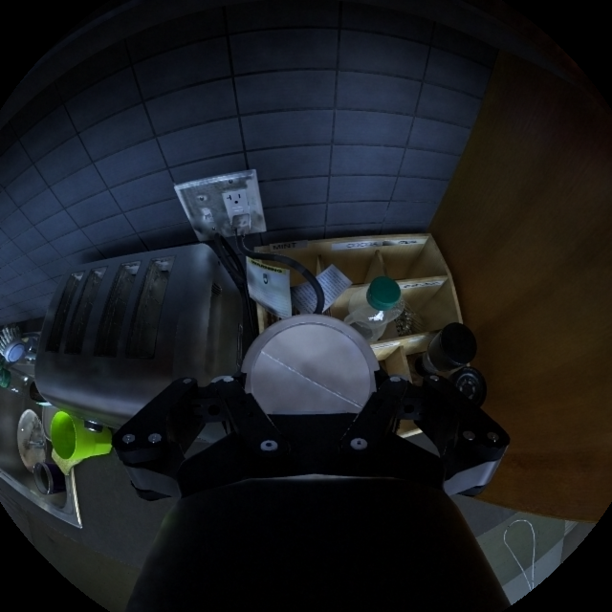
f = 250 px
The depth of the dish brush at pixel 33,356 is 251 millimeters.
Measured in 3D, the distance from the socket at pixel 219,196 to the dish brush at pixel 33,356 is 446 millimeters.
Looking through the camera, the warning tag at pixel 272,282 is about 264 millimeters away.
